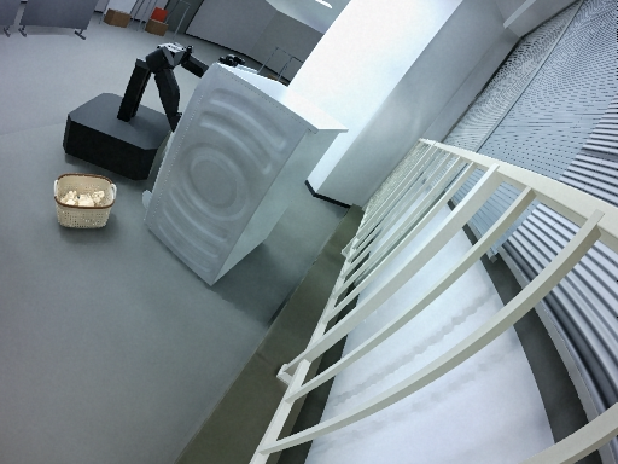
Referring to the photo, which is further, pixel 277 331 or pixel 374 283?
pixel 374 283

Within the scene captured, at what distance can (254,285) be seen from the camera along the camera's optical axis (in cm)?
143.4

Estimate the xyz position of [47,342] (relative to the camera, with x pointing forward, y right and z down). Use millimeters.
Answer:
(598, -859, 363)

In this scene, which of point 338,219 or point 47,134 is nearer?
point 47,134

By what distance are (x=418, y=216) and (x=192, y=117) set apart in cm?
137.2

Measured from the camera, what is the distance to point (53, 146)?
114.7 cm

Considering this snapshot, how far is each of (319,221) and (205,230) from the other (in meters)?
1.437

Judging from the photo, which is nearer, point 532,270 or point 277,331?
point 532,270

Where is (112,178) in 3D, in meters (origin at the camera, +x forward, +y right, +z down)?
(1.327, -1.116, -0.306)

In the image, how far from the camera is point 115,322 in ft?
2.737

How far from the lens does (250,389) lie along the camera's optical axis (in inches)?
35.35

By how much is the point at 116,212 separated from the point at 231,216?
676 millimetres

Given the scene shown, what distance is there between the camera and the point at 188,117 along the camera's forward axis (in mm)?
971

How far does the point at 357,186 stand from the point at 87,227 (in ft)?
8.321

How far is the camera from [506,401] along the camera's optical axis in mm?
389

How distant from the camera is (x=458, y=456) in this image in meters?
0.383

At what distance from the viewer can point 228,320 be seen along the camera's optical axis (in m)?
1.174
